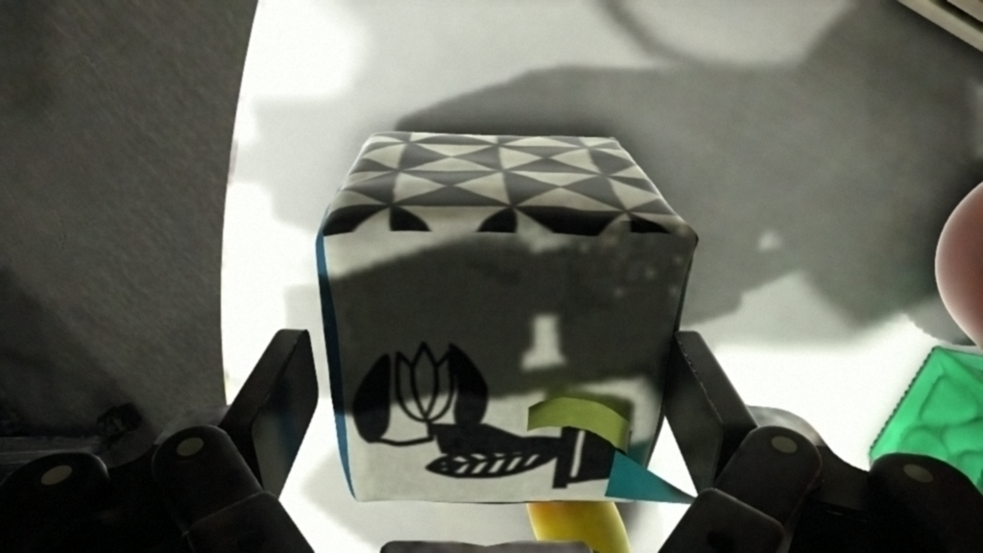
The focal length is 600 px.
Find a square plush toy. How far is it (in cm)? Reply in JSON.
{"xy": [443, 250], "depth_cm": 12.2}
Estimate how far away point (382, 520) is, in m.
0.268
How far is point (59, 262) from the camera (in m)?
1.027
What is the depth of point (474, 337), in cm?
13.3
